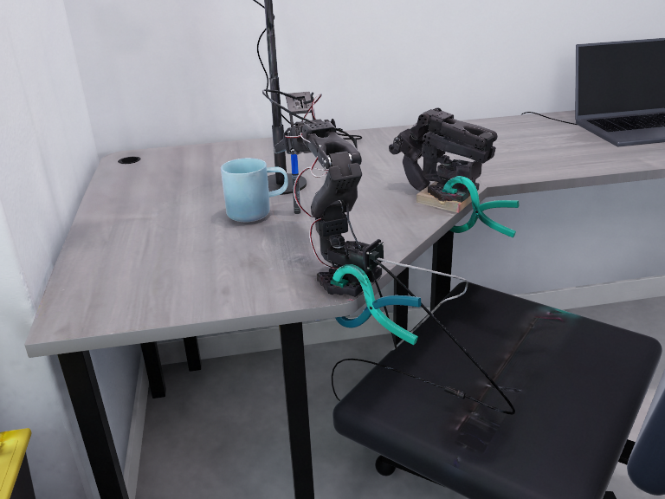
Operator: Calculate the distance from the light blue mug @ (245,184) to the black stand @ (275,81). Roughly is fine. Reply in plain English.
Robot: About 0.3m.
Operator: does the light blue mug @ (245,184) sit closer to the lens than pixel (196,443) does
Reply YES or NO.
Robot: YES.
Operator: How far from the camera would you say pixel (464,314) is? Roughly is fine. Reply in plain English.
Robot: 1.5m from the camera.
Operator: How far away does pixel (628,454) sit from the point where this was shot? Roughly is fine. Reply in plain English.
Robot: It's 1.2m away.
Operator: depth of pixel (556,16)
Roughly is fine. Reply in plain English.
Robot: Roughly 1.8m from the viewpoint.
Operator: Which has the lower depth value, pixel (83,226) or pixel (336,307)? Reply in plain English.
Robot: That would be pixel (336,307).
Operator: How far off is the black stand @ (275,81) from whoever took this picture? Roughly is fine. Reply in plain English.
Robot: Looks like 1.4m.
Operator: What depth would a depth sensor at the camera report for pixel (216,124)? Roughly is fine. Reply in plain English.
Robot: About 1.8m from the camera.
